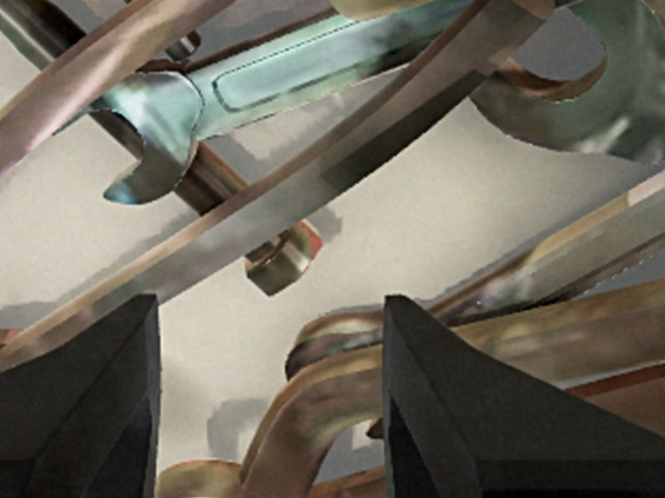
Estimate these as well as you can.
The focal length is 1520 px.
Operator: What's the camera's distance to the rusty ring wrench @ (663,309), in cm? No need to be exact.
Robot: approx. 25cm
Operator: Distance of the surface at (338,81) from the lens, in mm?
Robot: approx. 240mm
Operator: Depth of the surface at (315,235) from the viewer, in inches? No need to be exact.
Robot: approx. 11in
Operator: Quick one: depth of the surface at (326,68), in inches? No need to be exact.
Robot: approx. 9in
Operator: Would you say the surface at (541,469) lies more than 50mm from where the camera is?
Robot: yes
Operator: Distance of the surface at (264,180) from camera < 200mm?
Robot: no
